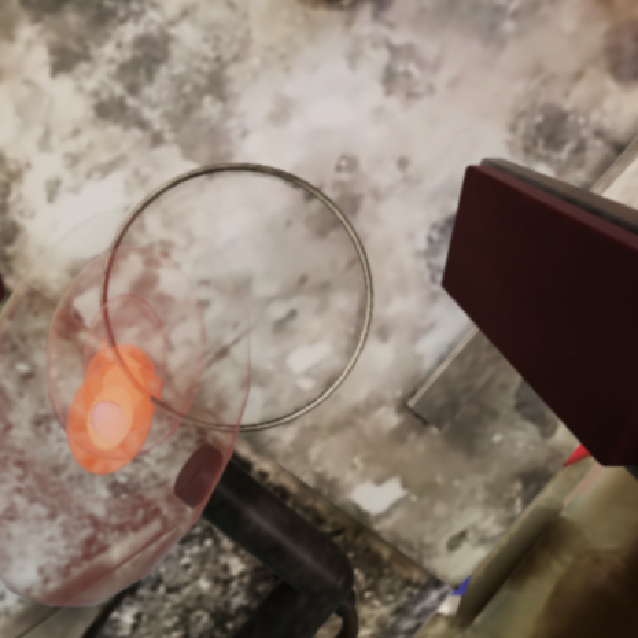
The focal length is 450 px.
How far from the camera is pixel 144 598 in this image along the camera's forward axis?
12.4 cm

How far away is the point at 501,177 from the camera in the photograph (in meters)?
0.072

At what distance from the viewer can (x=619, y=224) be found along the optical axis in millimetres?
56

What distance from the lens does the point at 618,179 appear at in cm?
10.9

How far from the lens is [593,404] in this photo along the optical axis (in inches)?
2.28

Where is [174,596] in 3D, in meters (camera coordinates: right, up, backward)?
(-0.040, -0.072, -0.125)

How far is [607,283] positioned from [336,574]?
0.094 meters

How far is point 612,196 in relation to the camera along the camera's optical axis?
0.110 m

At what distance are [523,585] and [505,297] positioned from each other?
411 mm

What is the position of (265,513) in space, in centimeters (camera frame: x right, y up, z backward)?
(-1.4, -4.4, -11.1)

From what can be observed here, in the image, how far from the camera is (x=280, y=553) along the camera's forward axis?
4.42 inches

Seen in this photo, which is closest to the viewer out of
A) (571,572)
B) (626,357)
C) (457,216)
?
(626,357)

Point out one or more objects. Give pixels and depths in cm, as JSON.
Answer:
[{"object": "silver wire ring", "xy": [365, 324], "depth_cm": 10.8}]

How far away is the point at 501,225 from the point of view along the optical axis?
0.071 m

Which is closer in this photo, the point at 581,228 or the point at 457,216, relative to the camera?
the point at 581,228

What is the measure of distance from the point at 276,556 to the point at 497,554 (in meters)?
0.353

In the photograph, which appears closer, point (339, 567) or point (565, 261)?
point (565, 261)

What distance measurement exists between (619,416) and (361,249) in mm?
60
